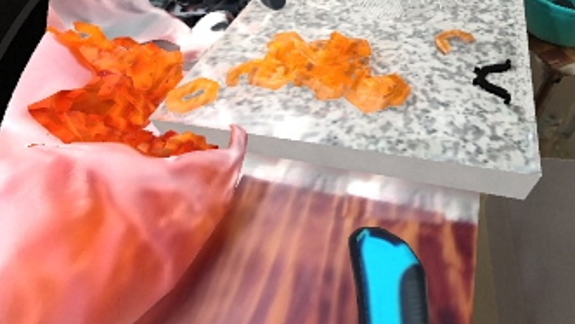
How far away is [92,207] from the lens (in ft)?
0.726

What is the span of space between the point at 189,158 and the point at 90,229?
0.189 ft

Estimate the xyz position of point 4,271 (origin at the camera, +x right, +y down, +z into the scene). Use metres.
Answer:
(-0.115, 0.047, 0.203)

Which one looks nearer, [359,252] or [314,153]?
[359,252]

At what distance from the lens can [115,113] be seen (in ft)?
0.969

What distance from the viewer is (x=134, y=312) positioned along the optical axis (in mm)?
230

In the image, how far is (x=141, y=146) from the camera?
10.76 inches

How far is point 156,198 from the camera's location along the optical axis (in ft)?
0.753

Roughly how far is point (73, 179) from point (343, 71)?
188mm

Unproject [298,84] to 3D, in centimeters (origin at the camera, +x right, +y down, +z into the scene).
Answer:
(1.9, -6.8, 28.4)

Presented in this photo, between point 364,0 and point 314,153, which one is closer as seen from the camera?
point 314,153

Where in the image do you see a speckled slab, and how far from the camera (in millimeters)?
(501, 136), 201 millimeters

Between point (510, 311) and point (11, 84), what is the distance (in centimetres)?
81.9

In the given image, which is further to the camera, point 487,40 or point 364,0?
point 364,0

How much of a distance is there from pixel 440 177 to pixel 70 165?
22.1 cm

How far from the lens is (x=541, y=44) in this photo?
0.634m

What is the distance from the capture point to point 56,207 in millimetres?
215

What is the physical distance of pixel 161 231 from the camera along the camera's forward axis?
0.757ft
